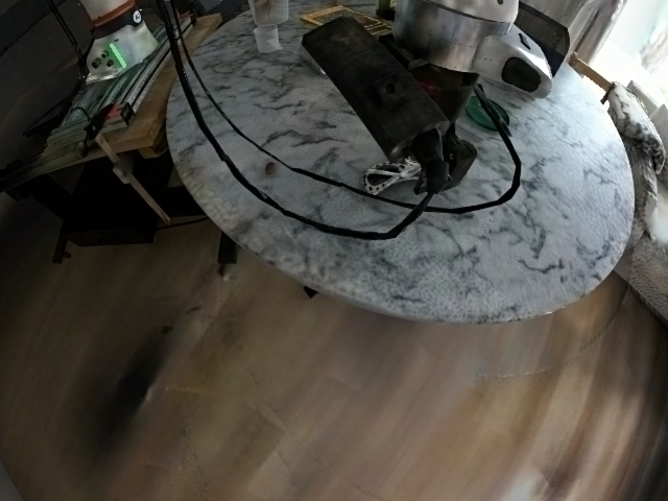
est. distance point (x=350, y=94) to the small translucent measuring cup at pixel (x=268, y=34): 434 mm.
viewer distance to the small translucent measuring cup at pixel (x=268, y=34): 438 mm.
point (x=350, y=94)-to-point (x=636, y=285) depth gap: 748 mm.
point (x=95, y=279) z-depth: 1078 mm.
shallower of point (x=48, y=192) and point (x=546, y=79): Point (x=546, y=79).
